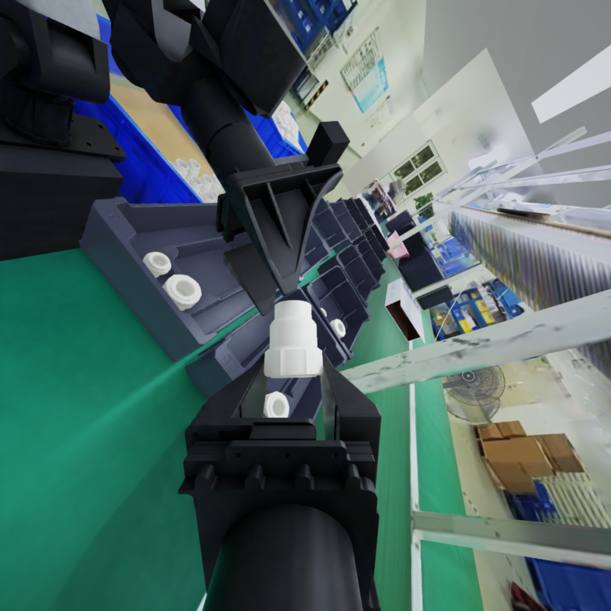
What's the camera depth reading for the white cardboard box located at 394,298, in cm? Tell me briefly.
Its depth is about 116.5 centimetres.

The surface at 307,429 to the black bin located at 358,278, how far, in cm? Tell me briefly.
My estimate is 90.3 centimetres.

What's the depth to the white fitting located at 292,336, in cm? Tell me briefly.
I'd say 15.8 centimetres.

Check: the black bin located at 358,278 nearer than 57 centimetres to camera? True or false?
false

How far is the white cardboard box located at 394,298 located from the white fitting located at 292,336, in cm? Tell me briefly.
About 111.7 centimetres, straight-line.

